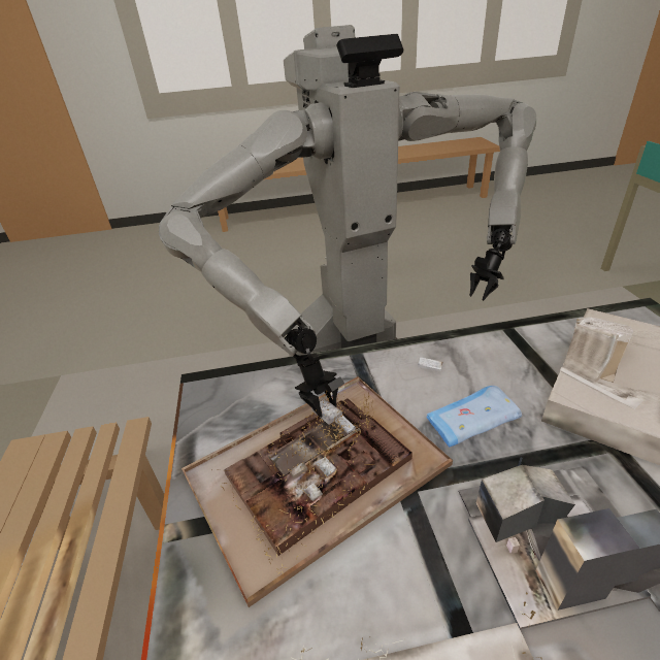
> At what distance from the camera does the building model at pixel (551, 562) appear?
Approx. 35.3 inches
> Say the depth of the brown architectural model at pixel (268, 473).
Approx. 47.1 inches
> How far away from the viewer does the surface at (237, 161) sit?
Approx. 47.6 inches
> Give the depth of the surface at (339, 508) relative to the camera.
Approx. 43.5 inches
> Depth of the surface at (355, 134) from the viewer?
Approx. 48.9 inches
> Please tell me the depth of the surface at (242, 466) as seen from the camera.
Approx. 47.5 inches
> Between the brown architectural model at pixel (268, 473) and the building model at pixel (551, 562), what's the distance?
Approx. 27.2 inches
> Say the depth of the surface at (231, 255).
Approx. 45.9 inches
